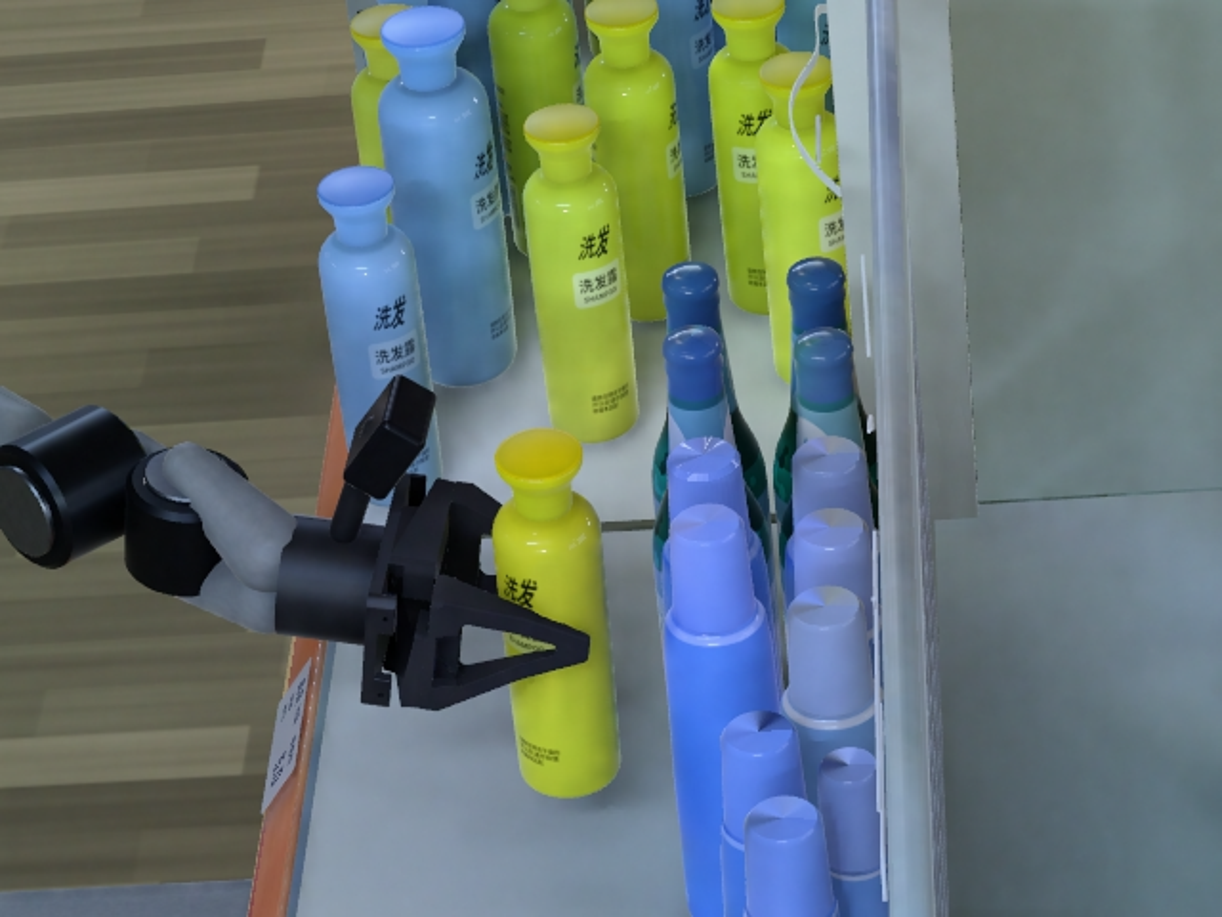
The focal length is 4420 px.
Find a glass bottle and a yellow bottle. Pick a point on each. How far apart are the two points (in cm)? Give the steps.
Glass bottle: pixel (695, 411), depth: about 205.0 cm
Yellow bottle: pixel (556, 562), depth: about 201.3 cm
Gap across the image: about 9.4 cm
Depth gap = 205.0 - 201.3 = 3.7 cm
Distance = sqrt(gap across the image^2 + depth gap^2) = sqrt(9.4^2 + 3.7^2) = 10.1 cm
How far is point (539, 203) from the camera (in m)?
2.319
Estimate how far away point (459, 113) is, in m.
2.359
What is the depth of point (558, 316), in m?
2.353
